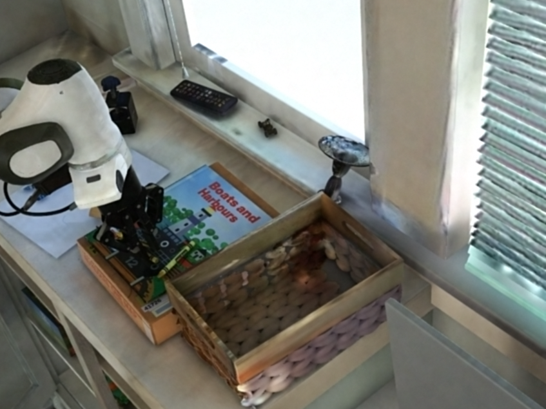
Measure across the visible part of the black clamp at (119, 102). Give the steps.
True size: about 12.2 cm
Edges: (112, 76), (128, 133)
Size in pixels = sqrt((128 - 112)^2 + (133 - 76)^2) = 59 px
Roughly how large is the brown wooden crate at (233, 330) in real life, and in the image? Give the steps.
True size: about 31.5 cm
Edges: (197, 353), (375, 236)
Size in pixels = sqrt((375 - 197)^2 + (353 - 236)^2) = 213 px
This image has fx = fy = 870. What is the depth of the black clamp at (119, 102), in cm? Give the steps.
Distance from the camera = focal length * true size / size in pixels = 870 * 12.2 / 59 = 179.9 cm
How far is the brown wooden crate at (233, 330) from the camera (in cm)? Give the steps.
Distance from the camera = focal length * true size / size in pixels = 870 * 31.5 / 213 = 128.7 cm
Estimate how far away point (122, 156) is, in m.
1.218
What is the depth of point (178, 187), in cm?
150.8
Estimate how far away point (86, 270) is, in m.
1.501
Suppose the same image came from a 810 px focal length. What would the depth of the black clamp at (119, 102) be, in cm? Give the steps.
Distance from the camera = focal length * true size / size in pixels = 810 * 12.2 / 59 = 167.5 cm
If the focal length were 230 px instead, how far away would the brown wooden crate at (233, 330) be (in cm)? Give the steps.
Distance from the camera = focal length * true size / size in pixels = 230 * 31.5 / 213 = 34.0 cm
